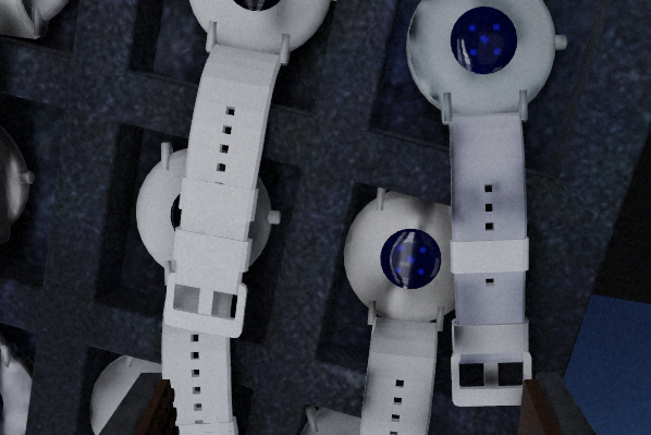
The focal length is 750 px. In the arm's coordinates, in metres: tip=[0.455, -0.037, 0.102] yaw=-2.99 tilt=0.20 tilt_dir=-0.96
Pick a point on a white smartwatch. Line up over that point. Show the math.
White smartwatch: at (454, 53)
Where the gripper would land: (373, 304)
Gap right in the image ≈ 0.024 m
Gap up in the image ≈ 0.079 m
Image right, in the arm's axes = (cos(yaw), sin(yaw)) = (cos(-2.99), sin(-2.99)) = (-0.989, -0.151)
Image up, in the arm's axes = (-sin(yaw), cos(yaw)) = (0.151, -0.989)
Move = gap right × image right + gap up × image up = 0.024 × (-0.989, -0.151) + 0.079 × (0.151, -0.989) = (-0.012, -0.082) m
New position = tip + move = (0.455, -0.037) + (-0.012, -0.082) = (0.443, -0.119) m
Length of the move = √((-0.012)² + (-0.082)²) = 0.083 m
Lined up before the move (within 0.02 m)? 0.083 ≥ 0.02, so no
